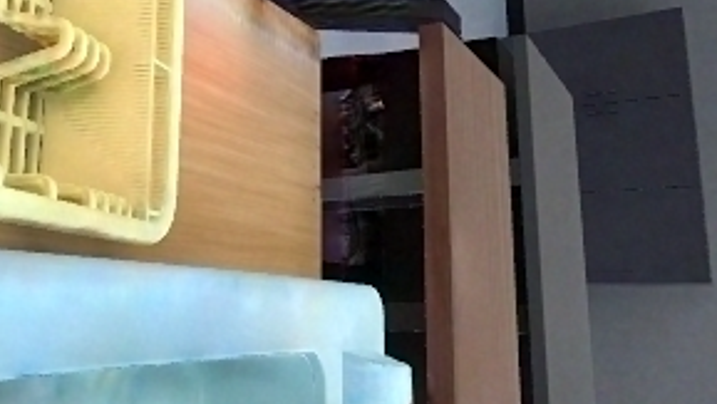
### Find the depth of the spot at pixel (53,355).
15.7 cm.

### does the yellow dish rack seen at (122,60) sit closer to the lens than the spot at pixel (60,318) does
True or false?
False.

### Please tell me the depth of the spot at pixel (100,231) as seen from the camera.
21.7 cm.

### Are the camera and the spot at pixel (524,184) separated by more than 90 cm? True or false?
True.

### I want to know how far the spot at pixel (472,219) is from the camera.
48.4 cm.

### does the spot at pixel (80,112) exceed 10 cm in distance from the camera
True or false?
True.

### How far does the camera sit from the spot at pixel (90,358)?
16.8 cm.

